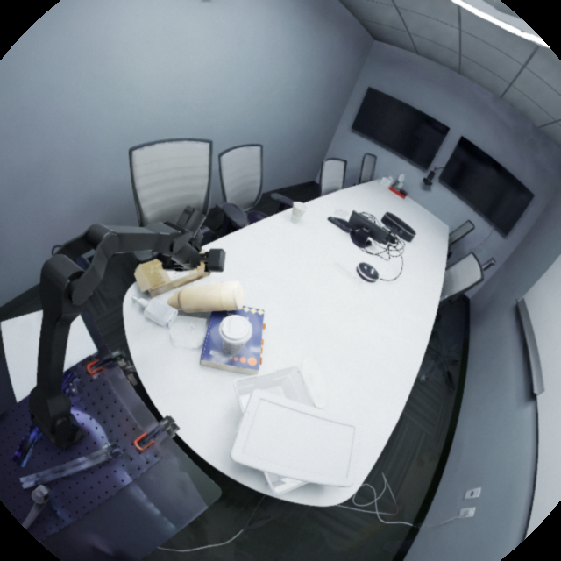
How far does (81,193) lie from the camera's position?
1186 millimetres

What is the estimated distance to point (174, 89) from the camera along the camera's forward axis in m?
1.220

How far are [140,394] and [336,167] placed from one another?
2286 mm

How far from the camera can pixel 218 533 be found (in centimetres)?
74.6

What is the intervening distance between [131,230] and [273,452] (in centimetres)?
56.4

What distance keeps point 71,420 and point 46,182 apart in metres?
1.466

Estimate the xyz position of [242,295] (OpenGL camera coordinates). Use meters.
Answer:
(-0.126, -0.051, -0.804)

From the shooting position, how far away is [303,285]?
1.095 m

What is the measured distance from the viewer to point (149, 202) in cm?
115.3

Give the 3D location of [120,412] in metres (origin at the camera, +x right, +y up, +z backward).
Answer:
(-0.356, -0.293, -0.410)

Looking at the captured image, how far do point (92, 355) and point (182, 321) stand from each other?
1.148ft

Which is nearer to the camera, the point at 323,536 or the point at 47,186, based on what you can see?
the point at 323,536

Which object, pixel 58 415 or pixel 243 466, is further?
pixel 243 466

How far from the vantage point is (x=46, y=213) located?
1.026m

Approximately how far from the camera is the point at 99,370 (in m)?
0.443

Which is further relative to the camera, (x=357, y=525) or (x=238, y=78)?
(x=238, y=78)

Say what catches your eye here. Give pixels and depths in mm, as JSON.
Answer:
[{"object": "white crumpled paper", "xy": [189, 326], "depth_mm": 783}, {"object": "chair", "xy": [337, 175], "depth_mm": 2072}, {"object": "white storage box lid", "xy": [327, 450], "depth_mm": 521}, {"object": "tan water bottle", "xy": [216, 299], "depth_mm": 743}, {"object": "clear pump bottle", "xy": [162, 310], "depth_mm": 744}]

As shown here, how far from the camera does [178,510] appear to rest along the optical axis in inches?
12.46
